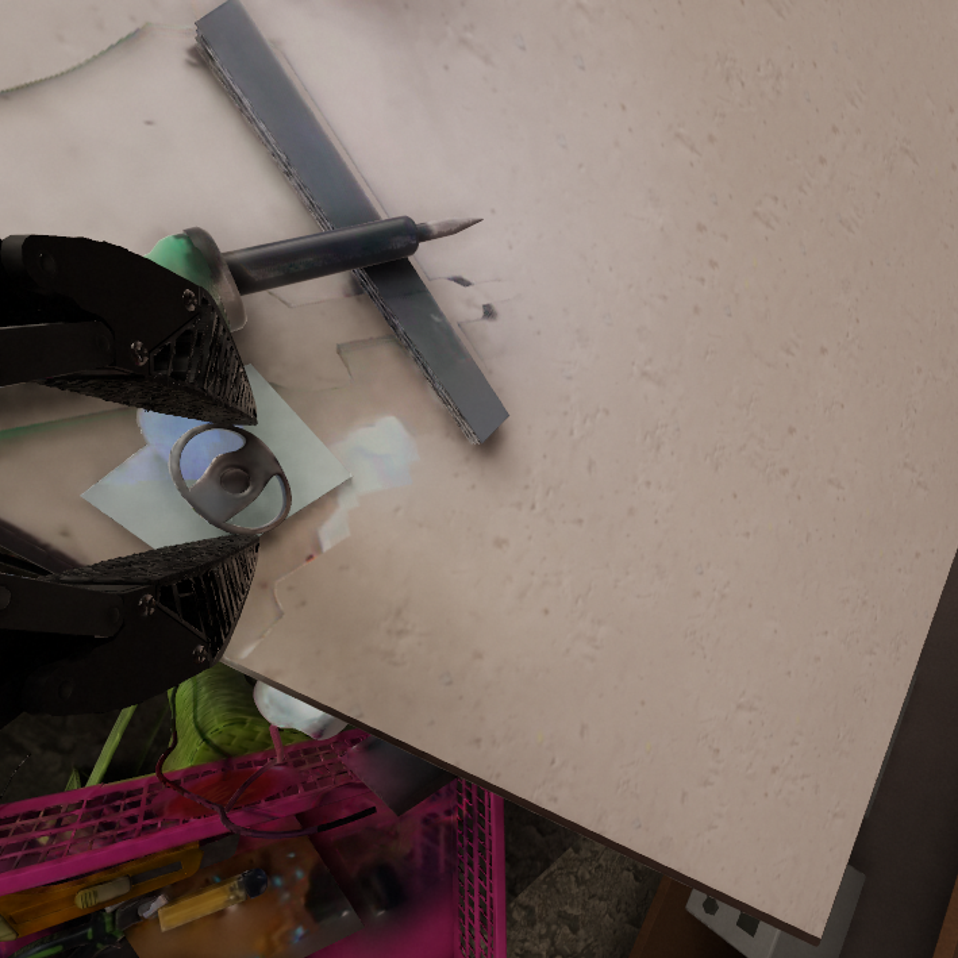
Along the gripper's pointing direction, the yellow utility knife located at x=95, y=895 lies ahead of the fingertips by 215 mm.
Along the gripper's pointing direction, the dark blue-grey strip located at x=285, y=133 lies ahead of the fingertips by 22 mm.
Compared with the jaws, the yellow utility knife located at x=95, y=895 is off to the left.
The lateral move that lines the hand up with the dark blue-grey strip located at x=285, y=133 is 7 mm right.
In the camera picture, the vertical way to aim at the yellow utility knife located at x=95, y=895 is down.
